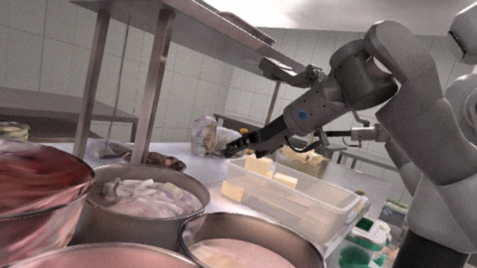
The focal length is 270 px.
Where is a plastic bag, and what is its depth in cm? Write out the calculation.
Location: (204, 145)
Opposite edges: (204, 115), (204, 157)
Apparent span = 157 - 115 = 42 px
Physical span ≈ 20.8 cm
Distance = focal length · physical span / apparent span = 270 · 20.8 / 42 = 133.7 cm
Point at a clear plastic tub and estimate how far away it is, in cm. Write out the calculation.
Location: (304, 208)
Opposite edges: (227, 174), (345, 221)
Apparent span = √((345 - 227)² + (221 - 174)²) = 127 px
Physical span ≈ 35.1 cm
Distance = focal length · physical span / apparent span = 270 · 35.1 / 127 = 74.6 cm
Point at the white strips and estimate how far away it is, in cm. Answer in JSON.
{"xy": [156, 196], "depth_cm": 45.0}
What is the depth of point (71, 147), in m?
0.984
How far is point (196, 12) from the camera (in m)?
0.517
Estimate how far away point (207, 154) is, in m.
1.300
